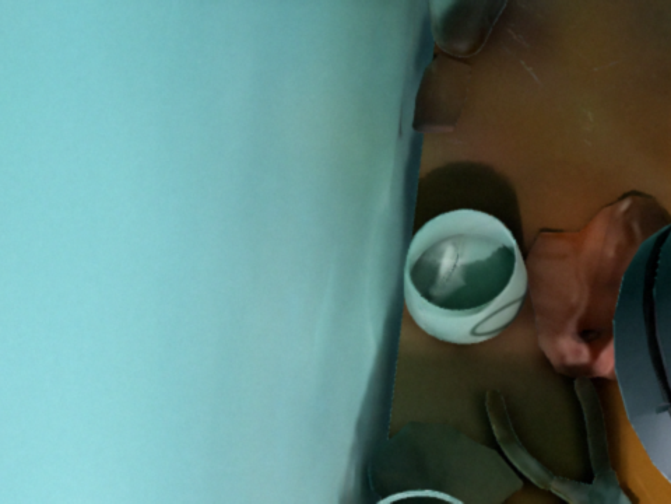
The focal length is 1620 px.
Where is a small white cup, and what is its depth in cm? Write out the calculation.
Pixel: (469, 259)
Opposite edges: (466, 210), (466, 343)
Size in the image = 343 - 210 = 133 px
Actual size ~ 6.6 cm
Distance = focal length * actual size / size in the image = 1620 * 6.6 / 133 = 80.4 cm
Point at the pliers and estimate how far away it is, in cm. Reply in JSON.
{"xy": [520, 457], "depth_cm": 76.7}
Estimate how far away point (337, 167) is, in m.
0.672
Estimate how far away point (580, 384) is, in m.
0.781
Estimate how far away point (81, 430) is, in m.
0.359
